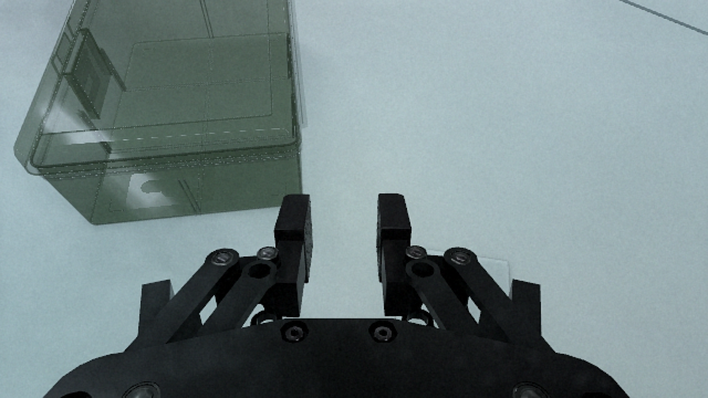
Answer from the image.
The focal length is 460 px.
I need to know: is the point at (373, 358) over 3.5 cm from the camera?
Yes.
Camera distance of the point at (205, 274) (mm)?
About 99 mm.
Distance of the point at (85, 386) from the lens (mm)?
About 72 mm.
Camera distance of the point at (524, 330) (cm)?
About 8.6 cm.
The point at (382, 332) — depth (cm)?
About 8.2 cm.
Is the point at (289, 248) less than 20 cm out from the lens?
Yes.
